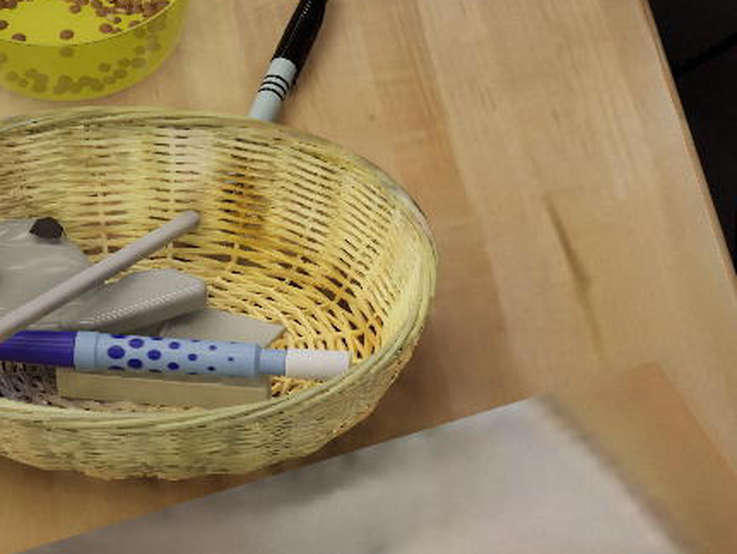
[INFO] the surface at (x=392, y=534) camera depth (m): 1.4
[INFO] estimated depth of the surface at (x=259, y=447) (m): 1.4
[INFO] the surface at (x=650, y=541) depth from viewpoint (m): 1.4
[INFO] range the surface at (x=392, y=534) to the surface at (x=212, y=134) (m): 0.2
